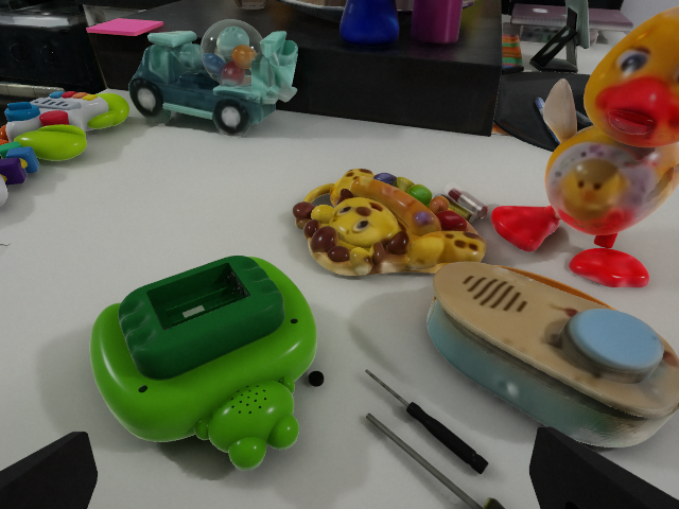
Measured from the camera, the teal toy mixer truck near (254, 76) sits behind the green frog toy near (170, 383) by 30 centimeters.
The picture puts point (376, 483) at a depth of 22 centimeters.
The camera depth at the yellow lion toy near (417, 223) is 35 centimeters.
Comparing how far point (178, 18) and point (462, 175) are from the camera, the nearer is point (462, 175).
Of the pair point (237, 345) and the yellow duck toy near (633, 147), the one farther out is the yellow duck toy near (633, 147).
The nearer to the camera, of point (359, 190) and point (582, 186), is point (582, 186).
Looking through the camera, point (490, 221) is about 40 centimeters away.
The vector from the yellow lion toy near (417, 223) to the yellow duck toy near (633, 147) has a length of 15 centimeters.
